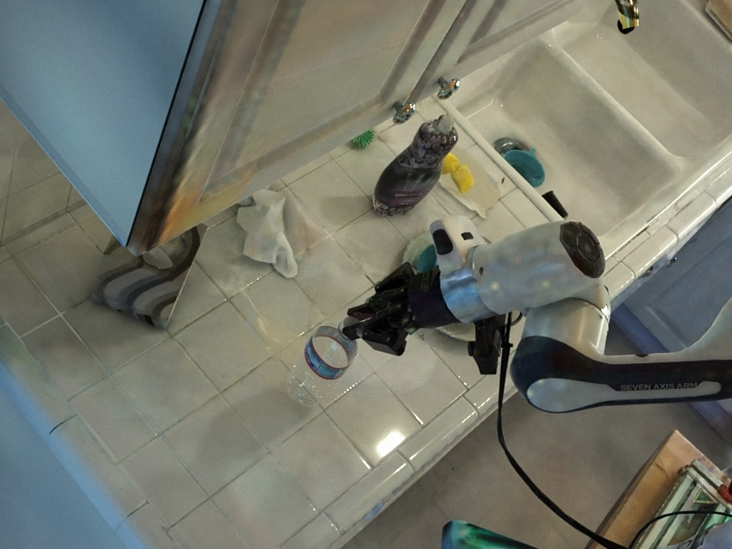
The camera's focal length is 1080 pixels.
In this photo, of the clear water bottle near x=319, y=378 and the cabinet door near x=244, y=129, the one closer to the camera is the cabinet door.
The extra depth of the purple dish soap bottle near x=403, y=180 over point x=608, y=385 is 0.56 m.
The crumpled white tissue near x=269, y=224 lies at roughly 1.68 m from the camera.
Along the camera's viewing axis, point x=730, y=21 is 2.42 m out.
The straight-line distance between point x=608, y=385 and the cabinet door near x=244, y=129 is 0.50 m.
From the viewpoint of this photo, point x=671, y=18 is 2.49 m away.
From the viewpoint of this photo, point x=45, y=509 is 1.66 m away.
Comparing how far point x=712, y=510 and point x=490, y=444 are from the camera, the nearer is point x=712, y=510.
